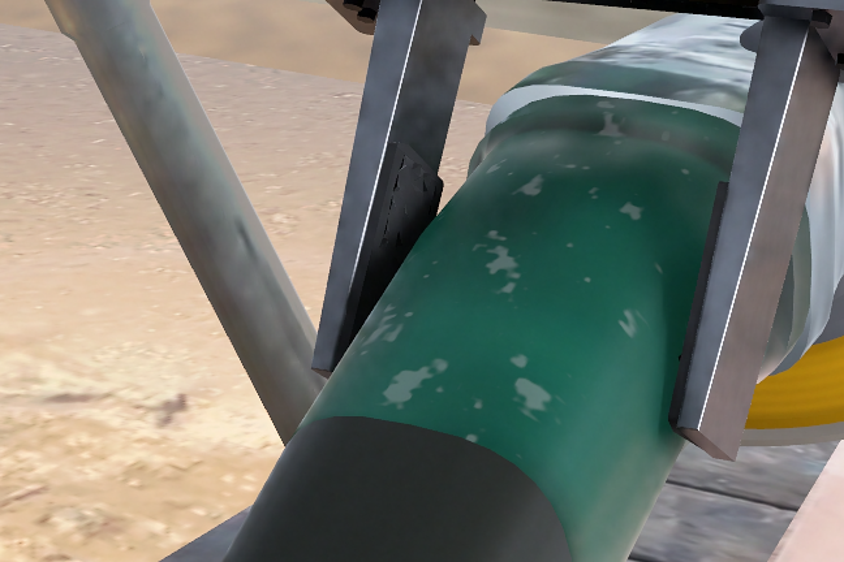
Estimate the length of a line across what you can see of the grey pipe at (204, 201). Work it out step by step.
True size ≈ 3.4 cm
Endpoints: (168, 221), (240, 182)
Size in pixels = √((240 - 168)² + (221 - 182)²) = 82 px
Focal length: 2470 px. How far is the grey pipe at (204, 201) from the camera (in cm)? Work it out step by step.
Distance from the camera = focal length · true size / size in pixels = 2470 · 3.4 / 82 = 102.4 cm
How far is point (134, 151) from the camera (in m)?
1.00
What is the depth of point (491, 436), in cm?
37.8
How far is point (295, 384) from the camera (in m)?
1.02
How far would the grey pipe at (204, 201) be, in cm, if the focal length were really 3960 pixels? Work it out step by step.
Distance from the camera = focal length · true size / size in pixels = 3960 · 3.4 / 82 = 164.2 cm
